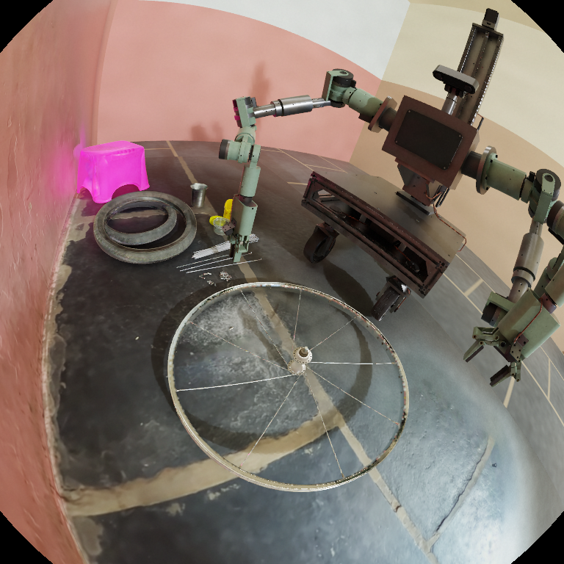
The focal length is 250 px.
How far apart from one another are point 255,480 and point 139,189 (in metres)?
1.36

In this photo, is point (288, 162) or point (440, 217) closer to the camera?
point (440, 217)

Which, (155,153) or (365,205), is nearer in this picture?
(365,205)

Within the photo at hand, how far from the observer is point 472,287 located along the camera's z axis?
1.44 m

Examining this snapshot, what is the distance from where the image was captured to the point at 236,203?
0.68 m

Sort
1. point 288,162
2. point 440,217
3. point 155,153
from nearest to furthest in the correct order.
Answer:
point 440,217 → point 155,153 → point 288,162

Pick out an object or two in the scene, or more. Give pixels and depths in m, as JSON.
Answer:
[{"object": "large black tyre", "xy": [178, 205], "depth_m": 0.972}, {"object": "steel tumbler", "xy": [197, 188], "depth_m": 1.125}, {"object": "spoked bicycle wheel", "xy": [305, 353], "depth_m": 0.543}, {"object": "pink plastic stool", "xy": [109, 174], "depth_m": 0.919}]

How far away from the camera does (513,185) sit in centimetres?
45.9

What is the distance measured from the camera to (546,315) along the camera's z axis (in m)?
0.24

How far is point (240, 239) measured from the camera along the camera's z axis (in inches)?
28.24

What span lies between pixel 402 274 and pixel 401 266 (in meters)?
0.03

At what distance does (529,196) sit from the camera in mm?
432

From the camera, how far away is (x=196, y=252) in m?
0.89

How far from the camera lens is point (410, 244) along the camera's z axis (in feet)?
2.08

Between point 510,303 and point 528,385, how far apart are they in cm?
108.2

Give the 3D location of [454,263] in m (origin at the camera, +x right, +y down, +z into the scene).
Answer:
(1.374, -0.149, 1.657)

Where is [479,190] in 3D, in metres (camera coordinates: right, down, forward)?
(0.611, -0.282, 0.567)

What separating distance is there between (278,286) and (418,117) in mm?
744
